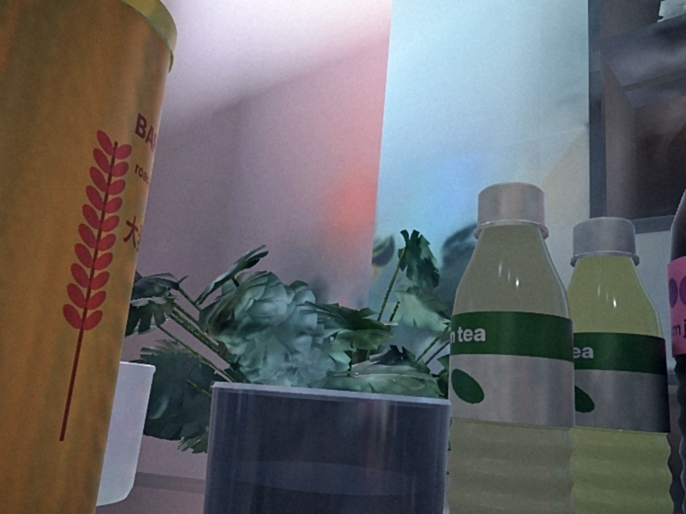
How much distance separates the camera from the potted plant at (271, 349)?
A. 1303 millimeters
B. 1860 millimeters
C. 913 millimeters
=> C
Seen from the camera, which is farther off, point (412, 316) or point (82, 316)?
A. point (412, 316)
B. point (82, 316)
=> A
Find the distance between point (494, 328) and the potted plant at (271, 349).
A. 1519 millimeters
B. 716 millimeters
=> B
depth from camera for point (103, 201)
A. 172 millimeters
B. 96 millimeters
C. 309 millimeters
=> A
